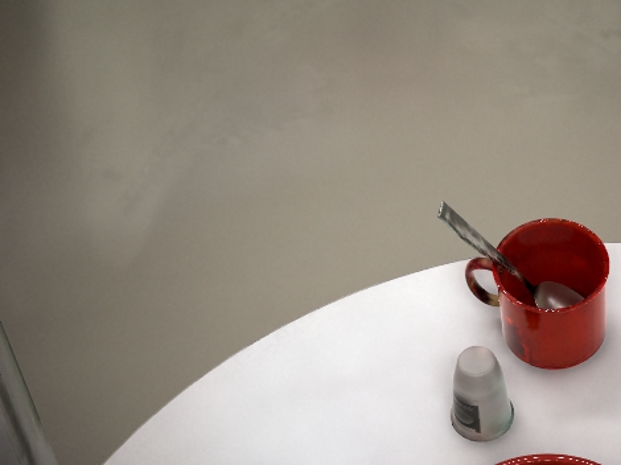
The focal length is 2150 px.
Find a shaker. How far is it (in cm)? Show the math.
Location: (492, 406)
Opposite edges: (453, 394), (508, 394)
Span in pixels = 508 - 453 = 55 px
True span ≈ 4.1 cm
Depth = focal length * true span / span in pixels = 2150 * 4.1 / 55 = 160.3 cm
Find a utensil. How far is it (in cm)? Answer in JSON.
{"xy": [543, 292], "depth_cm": 161.4}
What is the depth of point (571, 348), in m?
1.587
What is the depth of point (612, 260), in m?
1.668
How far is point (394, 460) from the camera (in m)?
1.570
